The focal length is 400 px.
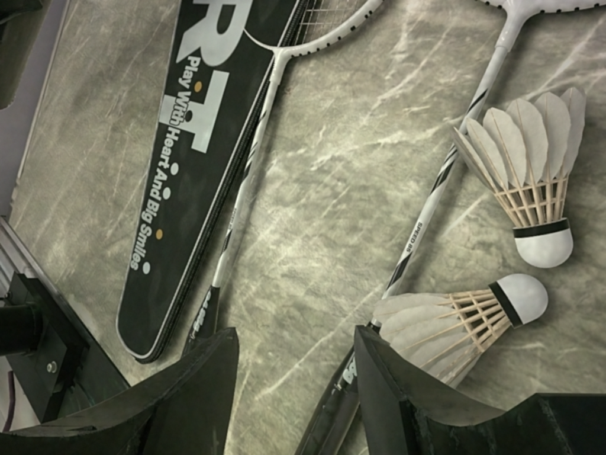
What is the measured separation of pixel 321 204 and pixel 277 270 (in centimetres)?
6.9

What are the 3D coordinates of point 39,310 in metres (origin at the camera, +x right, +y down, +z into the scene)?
(-0.350, 0.110, 0.536)

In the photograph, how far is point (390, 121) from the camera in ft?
0.964

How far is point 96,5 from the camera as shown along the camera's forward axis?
0.582 meters

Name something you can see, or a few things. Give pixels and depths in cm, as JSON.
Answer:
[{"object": "badminton racket", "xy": [209, 311], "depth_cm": 36.0}, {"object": "black racket bag", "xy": [197, 143], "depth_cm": 39.5}]

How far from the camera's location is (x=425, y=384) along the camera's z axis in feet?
0.290

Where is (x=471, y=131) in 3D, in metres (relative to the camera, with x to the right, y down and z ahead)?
(0.089, -0.051, 0.212)

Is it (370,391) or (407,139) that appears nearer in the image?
(370,391)

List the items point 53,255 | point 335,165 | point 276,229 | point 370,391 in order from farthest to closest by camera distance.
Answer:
point 53,255 > point 276,229 > point 335,165 > point 370,391

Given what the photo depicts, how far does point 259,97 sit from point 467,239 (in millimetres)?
211

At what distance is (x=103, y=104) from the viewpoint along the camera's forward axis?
544 mm

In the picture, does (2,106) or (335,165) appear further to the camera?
(2,106)

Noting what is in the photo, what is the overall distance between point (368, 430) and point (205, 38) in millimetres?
394

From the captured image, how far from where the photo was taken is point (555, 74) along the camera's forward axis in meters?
0.235

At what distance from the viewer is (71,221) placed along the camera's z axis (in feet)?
1.858

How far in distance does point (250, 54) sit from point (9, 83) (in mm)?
336

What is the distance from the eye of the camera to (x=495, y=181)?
235 millimetres

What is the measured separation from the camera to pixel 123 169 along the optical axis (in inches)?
19.64
